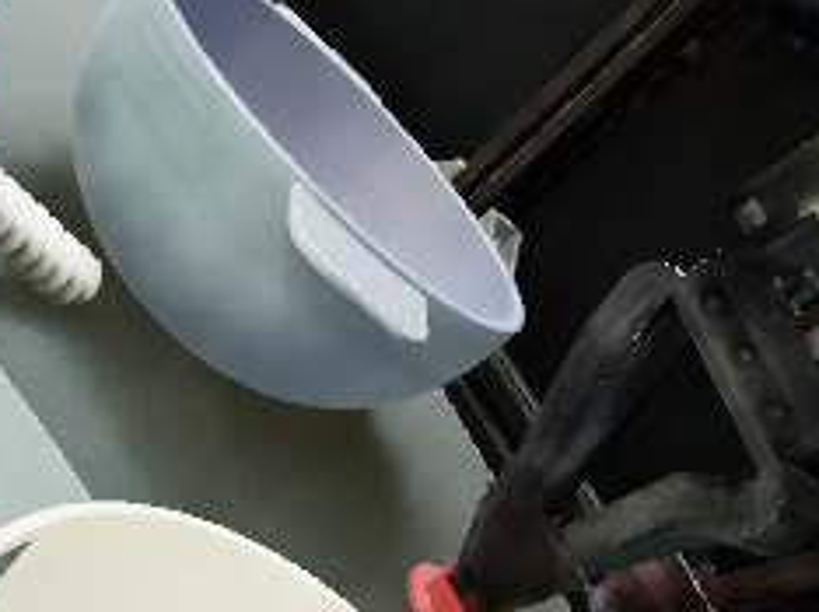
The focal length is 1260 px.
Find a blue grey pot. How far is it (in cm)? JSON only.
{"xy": [344, 267], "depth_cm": 23.1}
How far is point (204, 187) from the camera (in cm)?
24.5
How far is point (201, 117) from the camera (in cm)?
24.3
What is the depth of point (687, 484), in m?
0.215
